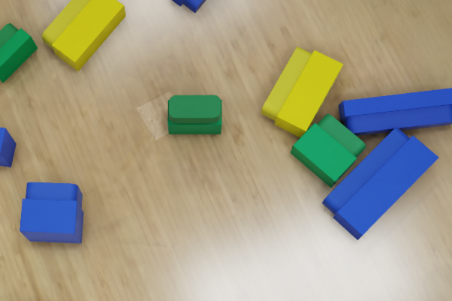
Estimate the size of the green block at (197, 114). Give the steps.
True size ≈ 6.2 cm
Endpoints: (168, 114), (222, 114)
Apparent size = 222 - 168 = 54 px
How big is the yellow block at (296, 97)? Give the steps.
True size ≈ 10.0 cm
Endpoints: (280, 127), (321, 53)
Apparent size = √((321 - 280)² + (127 - 53)²) = 85 px
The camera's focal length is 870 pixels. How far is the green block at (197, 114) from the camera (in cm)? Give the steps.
Depth = focal length × true size / apparent size = 870 × 6.2 / 54 = 99.9 cm
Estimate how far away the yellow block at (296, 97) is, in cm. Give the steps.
Depth = focal length × true size / apparent size = 870 × 10.0 / 85 = 102.4 cm
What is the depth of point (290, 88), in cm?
102.8
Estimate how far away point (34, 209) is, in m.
0.988
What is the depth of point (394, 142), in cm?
99.9
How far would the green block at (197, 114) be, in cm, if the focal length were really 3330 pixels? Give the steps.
Depth = focal length × true size / apparent size = 3330 × 6.2 / 54 = 382.3 cm
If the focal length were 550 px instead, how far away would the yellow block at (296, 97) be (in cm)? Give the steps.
Depth = focal length × true size / apparent size = 550 × 10.0 / 85 = 64.7 cm
